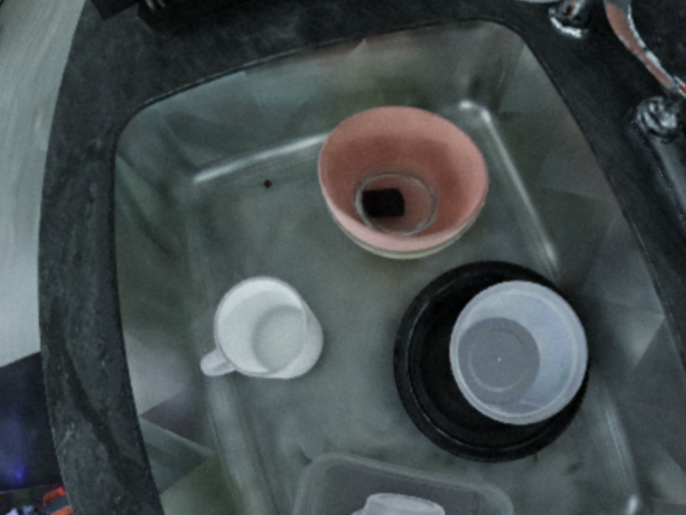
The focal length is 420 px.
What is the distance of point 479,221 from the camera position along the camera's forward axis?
425 mm

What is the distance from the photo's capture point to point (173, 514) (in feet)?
0.804

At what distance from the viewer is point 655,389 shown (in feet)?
0.854

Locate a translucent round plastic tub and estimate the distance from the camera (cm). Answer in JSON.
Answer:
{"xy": [534, 367], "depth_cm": 36.6}

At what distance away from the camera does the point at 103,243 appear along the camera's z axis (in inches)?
11.83

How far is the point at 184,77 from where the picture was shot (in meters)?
0.348

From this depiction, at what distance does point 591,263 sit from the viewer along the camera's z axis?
32.8cm

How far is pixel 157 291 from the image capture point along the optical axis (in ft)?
1.172

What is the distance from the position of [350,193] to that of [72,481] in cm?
35.6

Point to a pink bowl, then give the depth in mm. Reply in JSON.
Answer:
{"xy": [338, 153], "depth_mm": 386}

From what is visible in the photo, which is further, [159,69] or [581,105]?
[159,69]

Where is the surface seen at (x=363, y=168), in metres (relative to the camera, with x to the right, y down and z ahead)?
(0.019, -0.089, 0.416)

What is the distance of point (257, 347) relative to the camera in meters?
0.400

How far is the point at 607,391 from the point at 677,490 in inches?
4.94

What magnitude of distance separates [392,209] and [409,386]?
16.5 cm

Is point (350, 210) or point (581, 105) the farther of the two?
point (350, 210)

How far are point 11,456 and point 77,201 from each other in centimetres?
34.9

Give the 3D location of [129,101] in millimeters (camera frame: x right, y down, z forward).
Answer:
(-207, -146, 348)
